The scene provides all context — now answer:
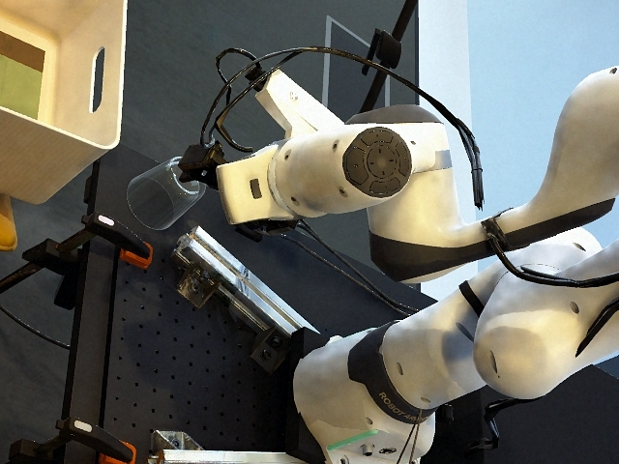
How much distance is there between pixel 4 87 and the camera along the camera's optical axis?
1.462 meters

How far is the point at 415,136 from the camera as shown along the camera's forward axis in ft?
3.978

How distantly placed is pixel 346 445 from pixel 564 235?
0.373 metres

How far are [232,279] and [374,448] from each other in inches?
10.83

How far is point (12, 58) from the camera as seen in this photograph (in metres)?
1.491

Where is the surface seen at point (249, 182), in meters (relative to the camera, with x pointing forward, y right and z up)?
(1.252, -0.063, 0.052)

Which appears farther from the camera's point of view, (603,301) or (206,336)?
(206,336)

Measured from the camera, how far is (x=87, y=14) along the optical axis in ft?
5.110

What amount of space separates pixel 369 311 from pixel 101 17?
579 millimetres

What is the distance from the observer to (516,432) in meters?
1.698

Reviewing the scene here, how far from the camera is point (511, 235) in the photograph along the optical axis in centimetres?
119.4

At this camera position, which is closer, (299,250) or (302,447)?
(302,447)

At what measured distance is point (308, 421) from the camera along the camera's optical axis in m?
1.477

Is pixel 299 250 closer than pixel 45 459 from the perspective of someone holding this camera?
No

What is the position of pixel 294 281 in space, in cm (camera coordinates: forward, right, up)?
(168.7, -2.1, -6.9)

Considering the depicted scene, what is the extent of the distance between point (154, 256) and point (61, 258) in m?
0.114

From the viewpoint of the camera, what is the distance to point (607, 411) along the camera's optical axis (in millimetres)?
1889

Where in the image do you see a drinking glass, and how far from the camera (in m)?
(158, 197), 1.502 m
